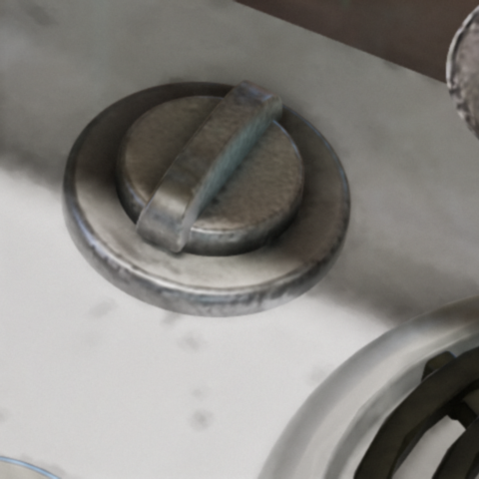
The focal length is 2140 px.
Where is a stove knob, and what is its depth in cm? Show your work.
Position in the image: (209, 191)
Edges: (119, 201), (299, 152)
Apparent size = √((299 − 119)² + (201 − 152)²) = 187 px
Physical size ≈ 3.5 cm
Depth = focal length × physical size ÷ apparent size = 2140 × 3.5 ÷ 187 = 40.1 cm
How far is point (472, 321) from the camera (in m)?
0.379
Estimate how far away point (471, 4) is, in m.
0.416
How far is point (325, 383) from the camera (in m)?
0.369
